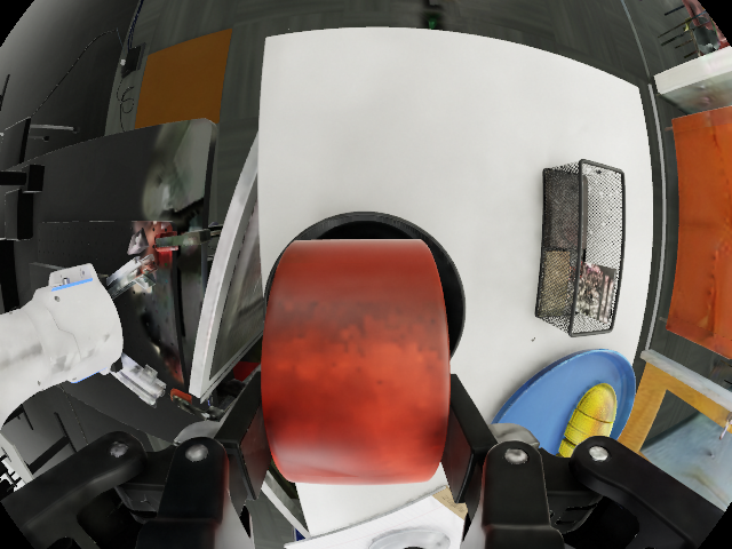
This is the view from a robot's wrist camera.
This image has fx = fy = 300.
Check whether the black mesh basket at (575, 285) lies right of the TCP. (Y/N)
Y
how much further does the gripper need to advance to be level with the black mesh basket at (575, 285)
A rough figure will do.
11 centimeters
